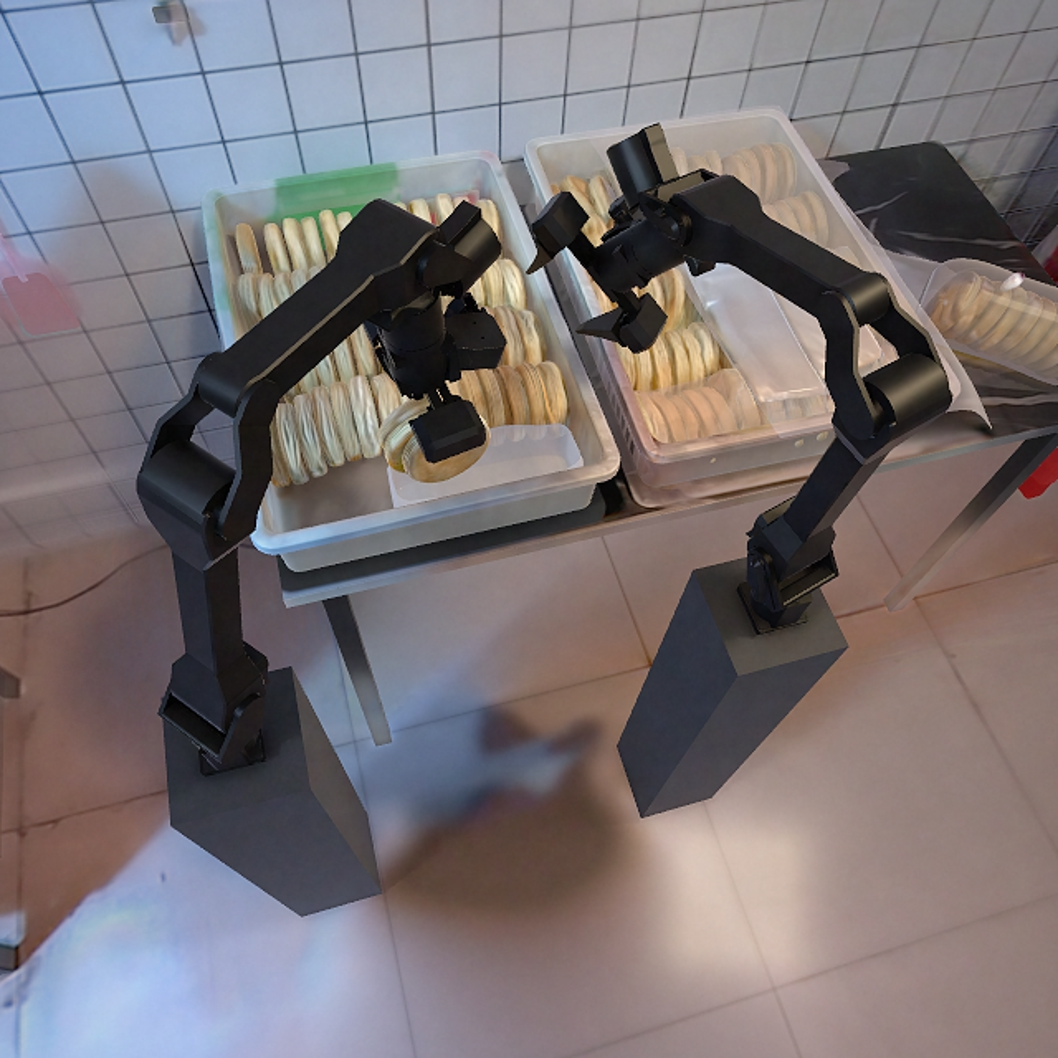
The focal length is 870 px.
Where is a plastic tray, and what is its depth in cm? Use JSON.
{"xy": [652, 465], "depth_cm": 105.3}
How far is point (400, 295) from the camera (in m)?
0.689
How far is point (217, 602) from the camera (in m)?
0.710
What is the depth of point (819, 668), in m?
1.053
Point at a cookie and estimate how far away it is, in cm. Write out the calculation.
Pixel: (313, 445)
Edge pixels: (300, 395), (318, 475)
Size in pixels = sqrt((318 - 300)^2 + (475 - 395)^2) = 82 px
Real size: about 9.9 cm
Depth = focal length * real size / size in pixels = 870 * 9.9 / 82 = 105.0 cm
